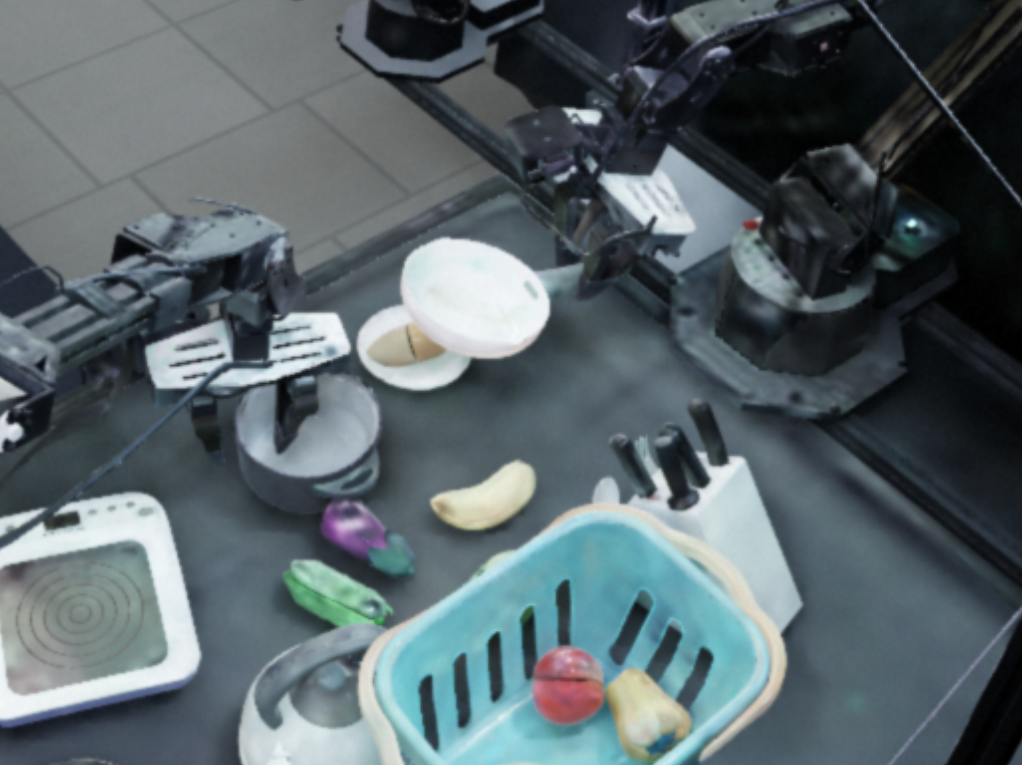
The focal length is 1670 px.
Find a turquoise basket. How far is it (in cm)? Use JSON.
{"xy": [744, 638], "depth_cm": 111.8}
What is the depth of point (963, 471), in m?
1.402
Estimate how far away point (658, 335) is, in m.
1.498
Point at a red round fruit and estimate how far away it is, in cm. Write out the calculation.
Position in the image: (576, 674)
Edge pixels: (567, 645), (567, 725)
Size in pixels = 725 - 645 = 80 px
Actual size ~ 5.4 cm
Depth = focal length * actual size / size in pixels = 1670 * 5.4 / 80 = 112.7 cm
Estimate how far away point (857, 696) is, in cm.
123.2
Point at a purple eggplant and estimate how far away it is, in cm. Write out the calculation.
Position in the image: (349, 536)
Edge pixels: (326, 509), (416, 568)
Size in pixels = sqrt((416 - 326)**2 + (568 - 509)**2) = 108 px
Actual size ~ 8.3 cm
Depth = focal length * actual size / size in pixels = 1670 * 8.3 / 108 = 128.3 cm
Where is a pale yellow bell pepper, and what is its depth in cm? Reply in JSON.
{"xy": [650, 720], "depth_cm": 115.0}
